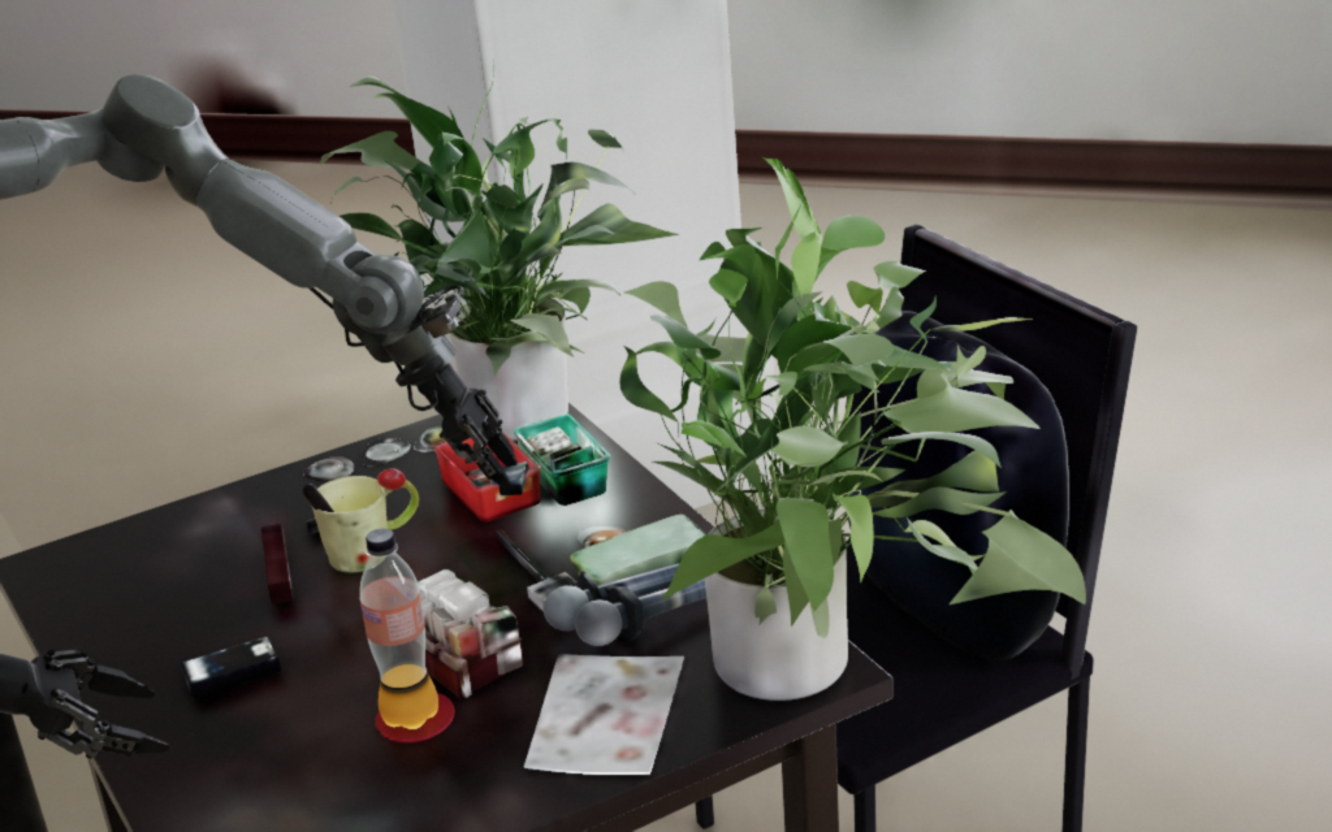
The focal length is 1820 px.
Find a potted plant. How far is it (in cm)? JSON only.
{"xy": [745, 570], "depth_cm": 200.5}
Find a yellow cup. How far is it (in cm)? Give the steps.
Position in the image: (357, 520)
Opposite edges: (320, 533), (418, 505)
Span in the image = sqrt((418 - 320)**2 + (533 - 505)**2) = 102 px
Real span ~ 13.3 cm
Distance from the camera = focal length * real span / span in the image = 1820 * 13.3 / 102 = 237.3 cm
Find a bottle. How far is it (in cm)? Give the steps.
Position in the image: (385, 588)
Opposite edges: (368, 642), (425, 633)
Span in the image = sqrt((425 - 368)**2 + (642 - 633)**2) = 58 px
Real span ~ 6.2 cm
Distance from the camera = focal length * real span / span in the image = 1820 * 6.2 / 58 = 194.6 cm
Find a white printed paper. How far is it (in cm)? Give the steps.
Position in the image: (605, 701)
Opposite edges: (541, 710), (667, 717)
Span in the image = sqrt((667 - 541)**2 + (717 - 710)**2) = 126 px
Real span ~ 14.4 cm
Distance from the camera = focal length * real span / span in the image = 1820 * 14.4 / 126 = 208.0 cm
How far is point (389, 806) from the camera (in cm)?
191.8
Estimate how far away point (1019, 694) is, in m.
2.48
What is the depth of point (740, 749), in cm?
197.5
